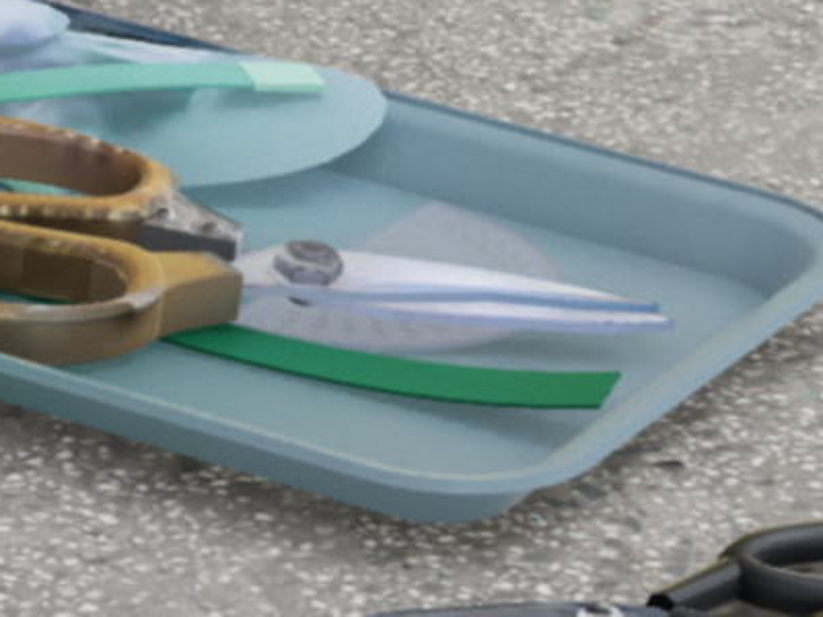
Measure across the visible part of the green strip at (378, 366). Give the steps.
Physical span ≈ 10.5 cm
Opposite edges: (158, 339), (608, 396)
Span in the image = √((608 - 158)² + (396 - 339)²) = 454 px
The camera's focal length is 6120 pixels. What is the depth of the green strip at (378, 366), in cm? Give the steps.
Depth = focal length · physical span / span in the image = 6120 · 10.5 / 454 = 141.5 cm
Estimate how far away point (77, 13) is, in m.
1.531
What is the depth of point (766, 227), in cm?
144.5
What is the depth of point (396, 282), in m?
1.389
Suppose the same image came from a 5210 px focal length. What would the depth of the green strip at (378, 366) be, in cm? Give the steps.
Depth = focal length · physical span / span in the image = 5210 · 10.5 / 454 = 120.5 cm
